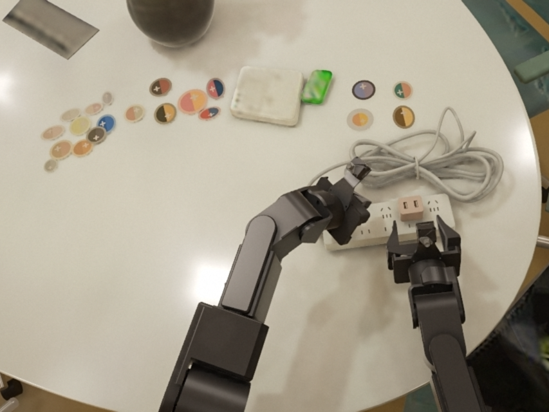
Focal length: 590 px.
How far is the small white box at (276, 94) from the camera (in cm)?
130.3
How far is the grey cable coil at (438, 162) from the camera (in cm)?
104.5
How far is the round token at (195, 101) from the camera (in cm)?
135.7
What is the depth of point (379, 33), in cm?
130.3
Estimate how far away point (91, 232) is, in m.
1.204
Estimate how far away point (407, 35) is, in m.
1.285
